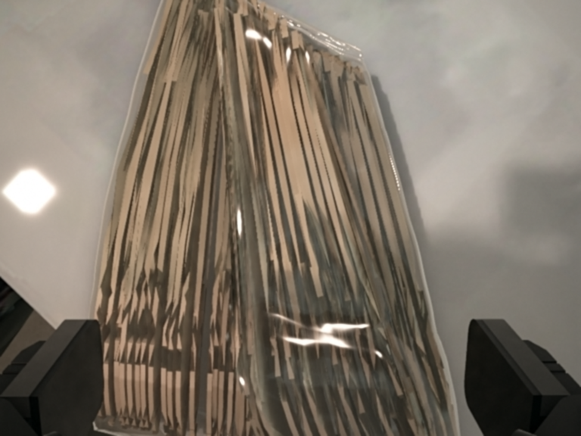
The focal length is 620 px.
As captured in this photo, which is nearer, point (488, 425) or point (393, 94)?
point (488, 425)

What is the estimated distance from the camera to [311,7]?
286 mm

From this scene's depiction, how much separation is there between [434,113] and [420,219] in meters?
0.050

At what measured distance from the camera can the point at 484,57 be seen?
289mm

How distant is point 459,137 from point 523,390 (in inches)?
7.64

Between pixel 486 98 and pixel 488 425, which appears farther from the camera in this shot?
pixel 486 98

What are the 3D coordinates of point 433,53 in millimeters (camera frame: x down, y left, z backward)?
(-76, -66, -288)

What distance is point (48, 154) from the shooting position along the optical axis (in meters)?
0.287

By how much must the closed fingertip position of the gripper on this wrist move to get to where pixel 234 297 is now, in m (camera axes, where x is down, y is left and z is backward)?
(-0.001, 0.019, -0.083)

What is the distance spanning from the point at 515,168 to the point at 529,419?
0.201 metres

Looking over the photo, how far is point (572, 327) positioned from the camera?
29.5cm

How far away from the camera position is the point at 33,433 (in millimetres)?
95

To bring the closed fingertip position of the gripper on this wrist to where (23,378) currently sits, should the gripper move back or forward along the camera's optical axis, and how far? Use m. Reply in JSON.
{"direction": "back", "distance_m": 0.039}

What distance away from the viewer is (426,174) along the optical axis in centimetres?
29.1

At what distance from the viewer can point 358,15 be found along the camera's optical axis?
0.942 feet

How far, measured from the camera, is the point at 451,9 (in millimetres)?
288

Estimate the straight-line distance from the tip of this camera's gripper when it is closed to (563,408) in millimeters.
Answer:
68

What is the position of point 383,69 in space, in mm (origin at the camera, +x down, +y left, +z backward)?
(-69, -43, -288)

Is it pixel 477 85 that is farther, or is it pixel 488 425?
pixel 477 85

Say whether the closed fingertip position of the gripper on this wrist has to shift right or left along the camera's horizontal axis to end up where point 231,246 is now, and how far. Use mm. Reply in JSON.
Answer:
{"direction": "left", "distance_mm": 21}

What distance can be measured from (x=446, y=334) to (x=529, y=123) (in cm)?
10.6

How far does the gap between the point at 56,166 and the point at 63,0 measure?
0.248 feet

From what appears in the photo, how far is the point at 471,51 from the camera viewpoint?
289 millimetres

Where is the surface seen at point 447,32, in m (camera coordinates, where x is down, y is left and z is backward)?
(-0.085, -0.072, -0.288)

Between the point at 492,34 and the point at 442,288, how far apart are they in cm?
12.0
